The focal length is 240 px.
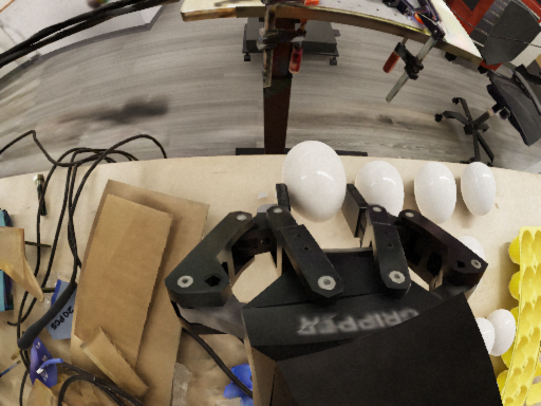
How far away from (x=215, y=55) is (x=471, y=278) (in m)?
1.77

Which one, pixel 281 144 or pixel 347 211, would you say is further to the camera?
pixel 281 144

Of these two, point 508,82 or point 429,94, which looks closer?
point 508,82

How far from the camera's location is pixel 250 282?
203 millimetres

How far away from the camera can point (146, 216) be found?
0.18 meters

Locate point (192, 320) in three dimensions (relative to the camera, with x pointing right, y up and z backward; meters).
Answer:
(-0.029, -0.045, -0.081)

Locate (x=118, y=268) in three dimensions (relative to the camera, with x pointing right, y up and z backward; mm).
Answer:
(-125, -54, -168)

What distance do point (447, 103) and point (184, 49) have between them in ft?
6.62

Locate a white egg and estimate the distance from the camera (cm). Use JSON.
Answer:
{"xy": [312, 160], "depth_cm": 15.0}

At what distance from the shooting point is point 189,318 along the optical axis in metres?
0.08

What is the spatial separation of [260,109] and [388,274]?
4.467ft

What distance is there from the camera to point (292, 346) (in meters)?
0.06

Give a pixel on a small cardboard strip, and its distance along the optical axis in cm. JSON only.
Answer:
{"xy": [111, 357], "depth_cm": 14.6}

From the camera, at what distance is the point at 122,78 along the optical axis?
138.8 centimetres

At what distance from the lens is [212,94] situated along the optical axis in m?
1.34

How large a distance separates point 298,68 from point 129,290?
1.739 feet

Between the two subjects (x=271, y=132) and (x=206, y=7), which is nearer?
(x=206, y=7)

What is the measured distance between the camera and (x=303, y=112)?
4.307 feet

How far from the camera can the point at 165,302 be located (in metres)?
0.17

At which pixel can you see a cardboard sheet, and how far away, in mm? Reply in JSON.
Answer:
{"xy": [128, 244], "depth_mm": 173}
